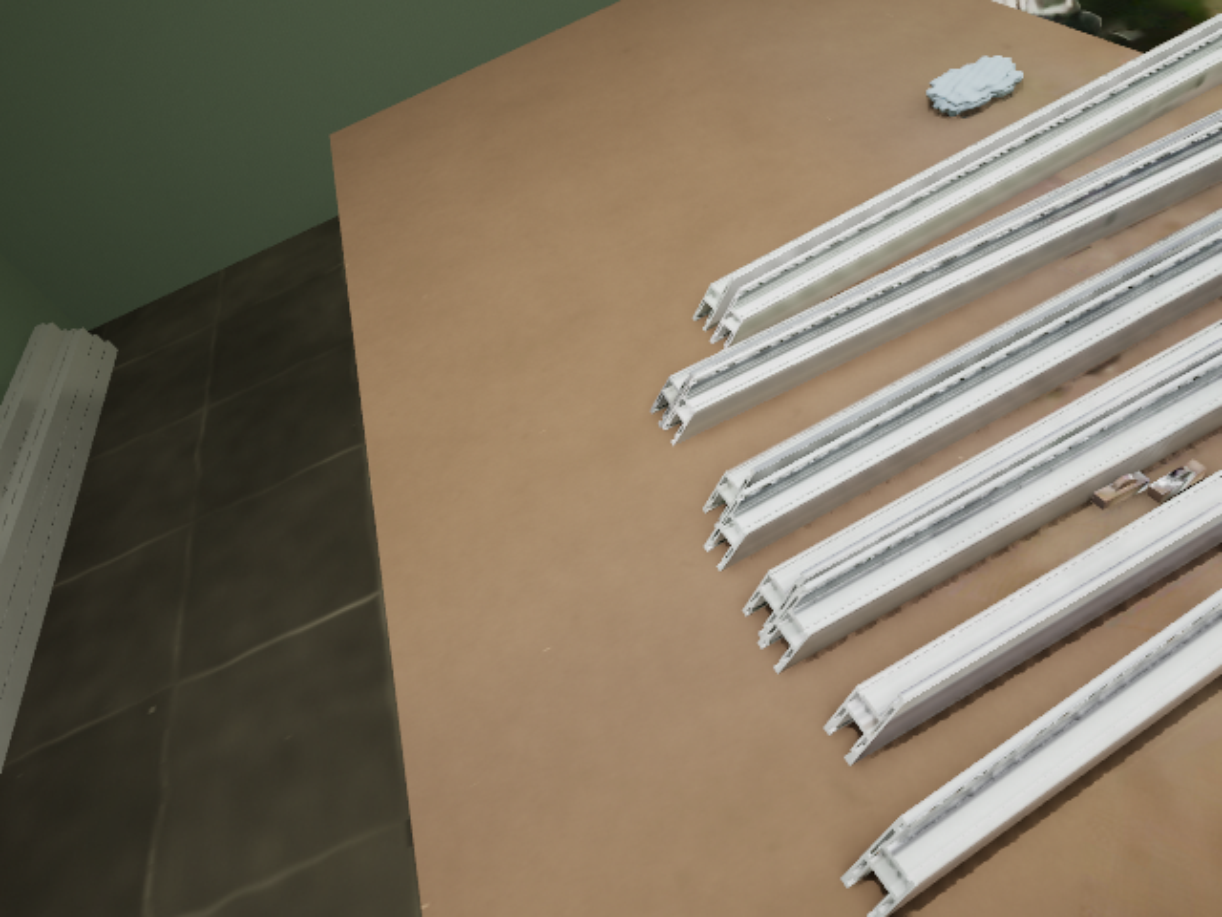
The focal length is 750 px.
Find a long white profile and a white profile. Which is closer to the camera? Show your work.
Long white profile: pixel (978, 797), depth ≈ 51.3 cm
White profile: pixel (1085, 470), depth ≈ 64.3 cm
Depths: 51.3 < 64.3
Closer to the camera: long white profile
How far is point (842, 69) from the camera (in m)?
1.287
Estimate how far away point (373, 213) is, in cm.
147.4
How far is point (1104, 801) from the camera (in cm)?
51.9
